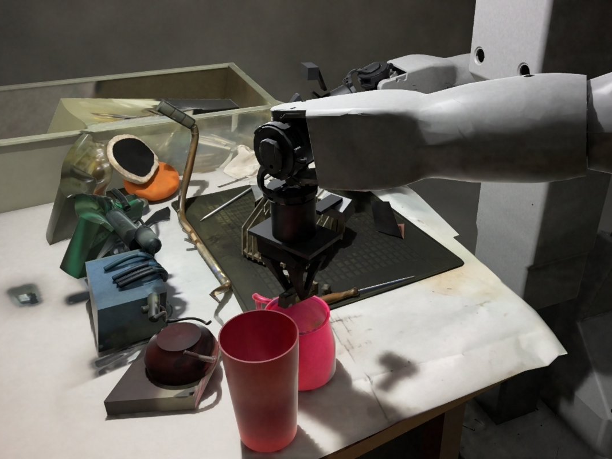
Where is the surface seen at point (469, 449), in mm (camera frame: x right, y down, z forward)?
(370, 498, 1332)

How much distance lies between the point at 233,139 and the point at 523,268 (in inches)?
29.98

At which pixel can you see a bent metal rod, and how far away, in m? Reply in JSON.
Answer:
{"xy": [164, 110], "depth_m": 1.245}

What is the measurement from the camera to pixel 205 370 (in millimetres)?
834

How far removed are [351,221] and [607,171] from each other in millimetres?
731

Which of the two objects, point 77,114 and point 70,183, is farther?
point 77,114

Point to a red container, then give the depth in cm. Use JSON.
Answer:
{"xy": [252, 356], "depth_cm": 76.9}

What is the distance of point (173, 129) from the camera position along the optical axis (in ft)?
4.617

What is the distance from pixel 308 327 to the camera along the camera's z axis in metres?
0.906

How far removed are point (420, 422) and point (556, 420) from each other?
74.1cm

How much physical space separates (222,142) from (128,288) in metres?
0.632

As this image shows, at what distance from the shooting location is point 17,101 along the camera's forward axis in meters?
1.656

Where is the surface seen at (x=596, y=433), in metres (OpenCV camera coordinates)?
(0.638, 0.448, 1.289)

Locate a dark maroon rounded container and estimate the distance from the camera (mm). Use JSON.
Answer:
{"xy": [183, 360], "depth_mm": 821}

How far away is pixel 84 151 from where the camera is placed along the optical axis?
1.292 m

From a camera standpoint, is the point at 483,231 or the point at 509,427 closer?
the point at 483,231

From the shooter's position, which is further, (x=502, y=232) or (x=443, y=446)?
(x=502, y=232)

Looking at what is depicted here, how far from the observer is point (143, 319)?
936mm

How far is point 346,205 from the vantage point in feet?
2.615

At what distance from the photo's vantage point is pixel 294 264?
733 mm
